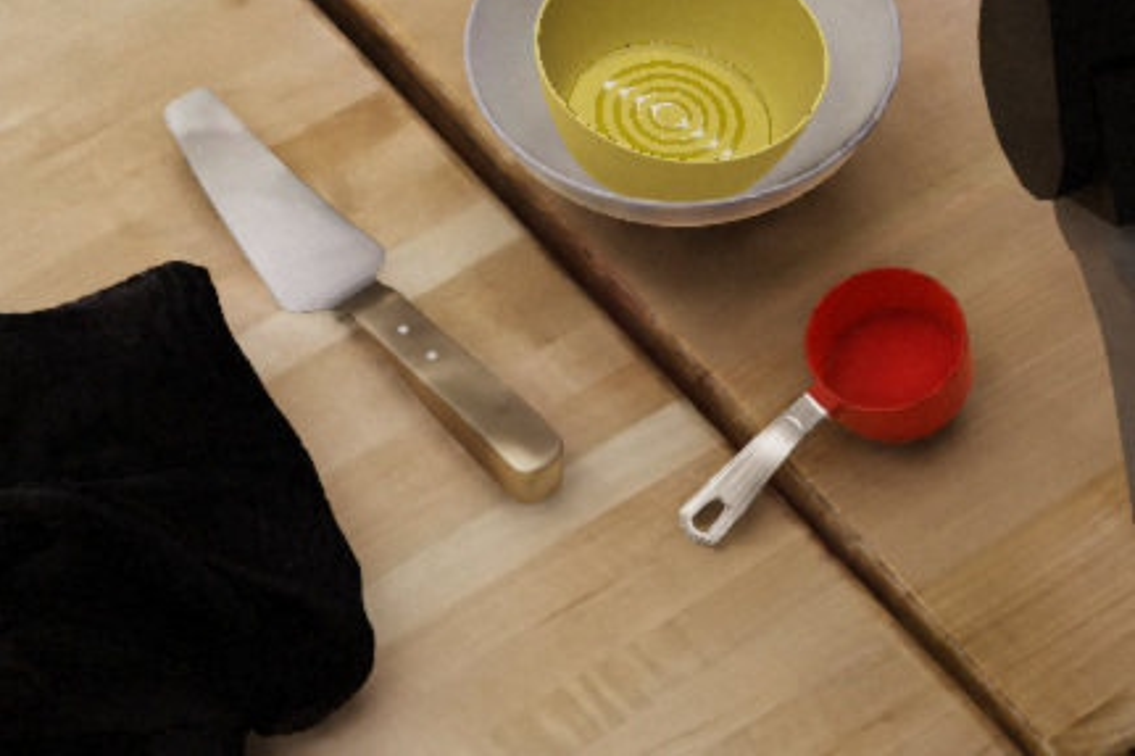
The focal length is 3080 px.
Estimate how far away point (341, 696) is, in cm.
112.6
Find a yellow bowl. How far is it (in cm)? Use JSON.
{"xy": [628, 51], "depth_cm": 129.6}
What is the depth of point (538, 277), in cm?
126.6
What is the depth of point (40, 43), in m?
1.38
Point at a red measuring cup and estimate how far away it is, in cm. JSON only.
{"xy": [857, 341], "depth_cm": 121.6}
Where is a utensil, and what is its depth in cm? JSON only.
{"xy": [296, 230], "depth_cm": 129.0}
